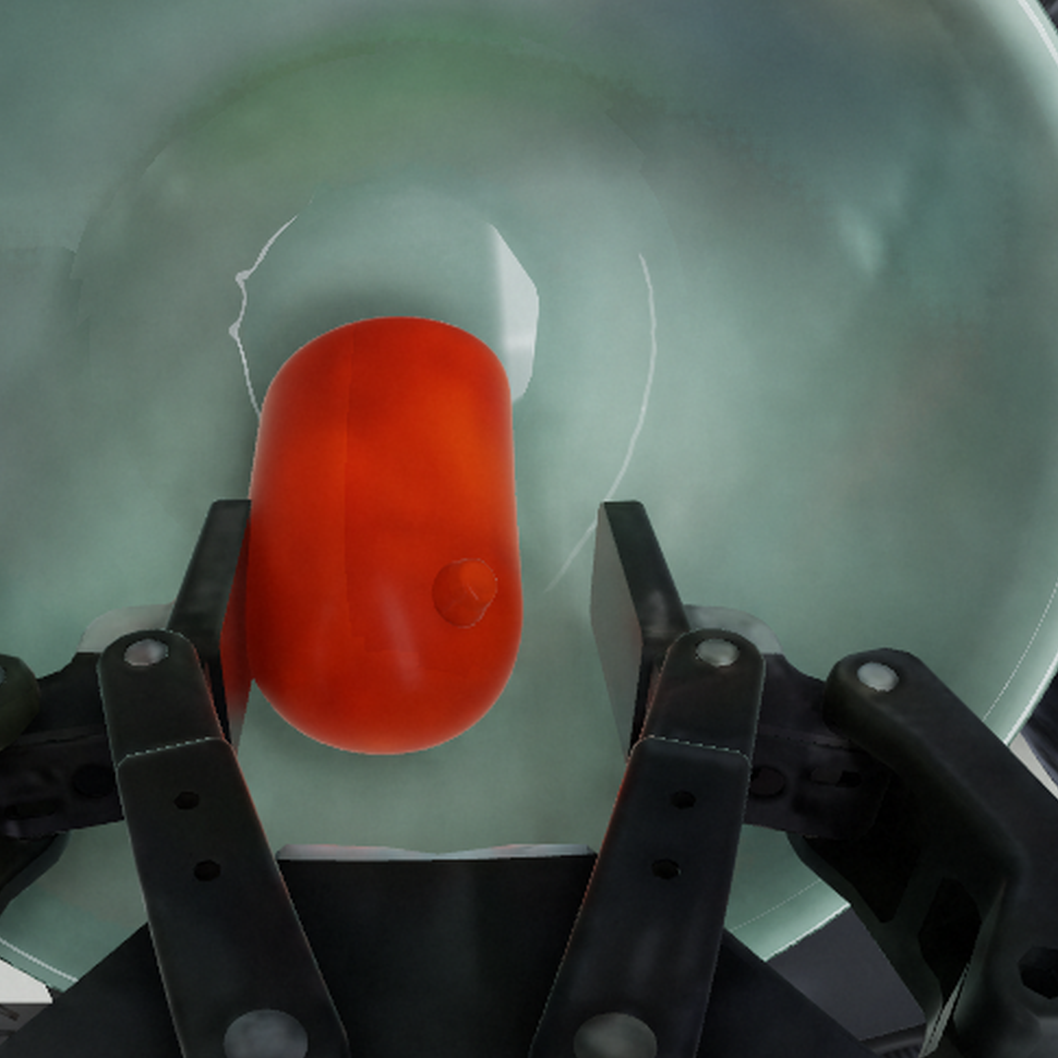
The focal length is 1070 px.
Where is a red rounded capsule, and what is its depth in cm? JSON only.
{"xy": [350, 537], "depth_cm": 13.9}
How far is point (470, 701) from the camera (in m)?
0.141
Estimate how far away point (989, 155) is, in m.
0.108
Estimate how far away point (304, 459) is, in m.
0.149
